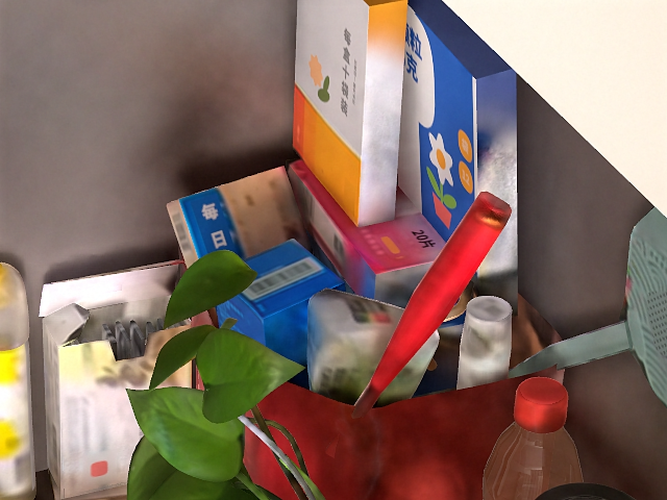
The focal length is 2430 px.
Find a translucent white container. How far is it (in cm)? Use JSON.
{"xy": [493, 341], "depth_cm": 134.0}
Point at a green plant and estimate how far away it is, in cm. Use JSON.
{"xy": [187, 429], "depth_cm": 119.1}
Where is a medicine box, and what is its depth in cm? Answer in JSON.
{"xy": [371, 51], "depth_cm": 134.3}
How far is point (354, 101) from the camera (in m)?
1.37
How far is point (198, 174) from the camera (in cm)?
146.3
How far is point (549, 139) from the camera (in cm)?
133.8
